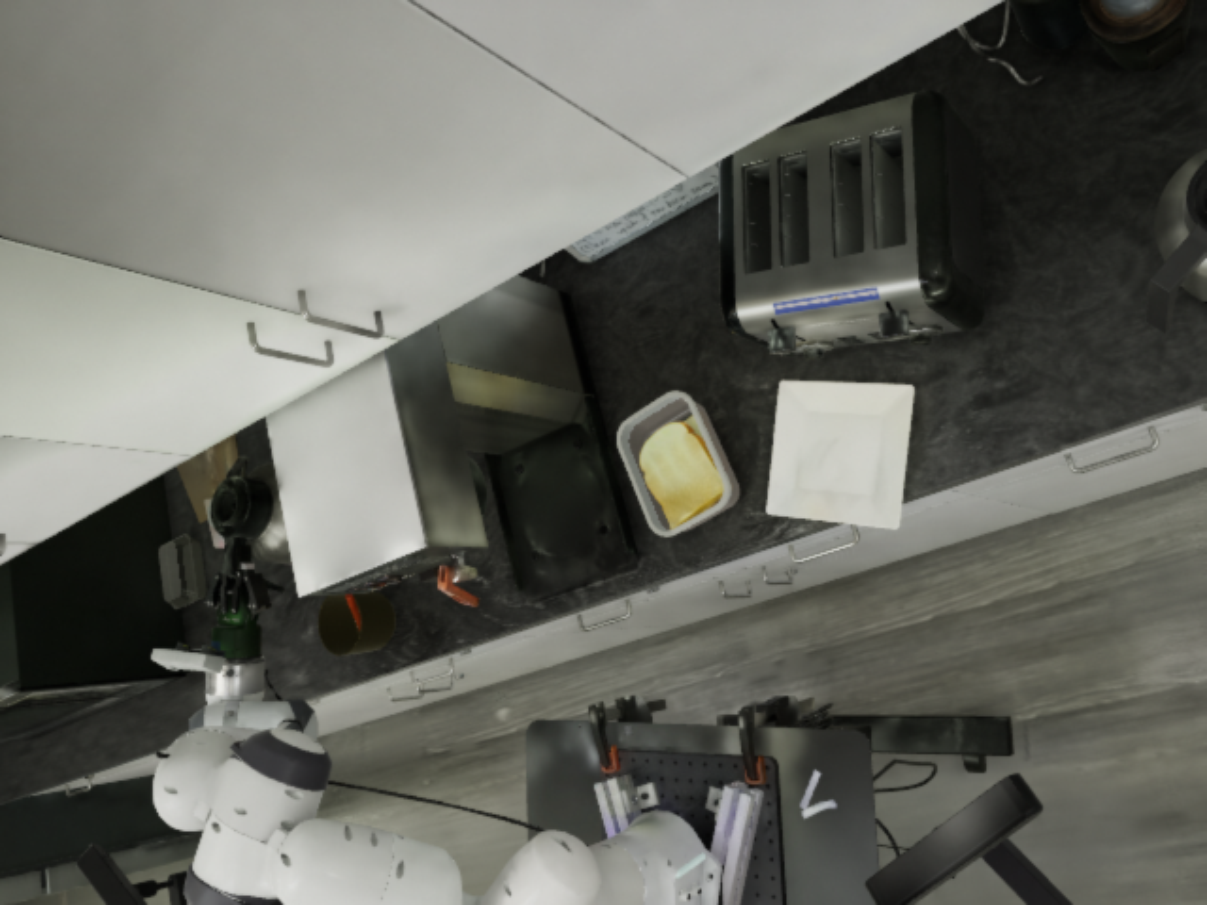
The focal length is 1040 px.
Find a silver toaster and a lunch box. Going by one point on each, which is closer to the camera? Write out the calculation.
Silver toaster: pixel (879, 249), depth ≈ 116.4 cm
Lunch box: pixel (630, 445), depth ≈ 150.7 cm
Comparison: 116.4 < 150.7
Closer: silver toaster
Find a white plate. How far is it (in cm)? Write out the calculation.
Pixel: (826, 442)
Edges: (832, 521), (847, 382)
Size in pixels = √((847 - 832)² + (521 - 382)²) = 140 px
Physical size ≈ 18.1 cm
Distance = focal length · physical size / size in pixels = 1040 · 18.1 / 140 = 134.5 cm
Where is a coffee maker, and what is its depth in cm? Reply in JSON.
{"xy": [527, 368], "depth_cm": 145.4}
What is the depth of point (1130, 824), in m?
1.893
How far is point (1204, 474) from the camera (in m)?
1.882
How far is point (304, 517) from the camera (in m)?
1.272
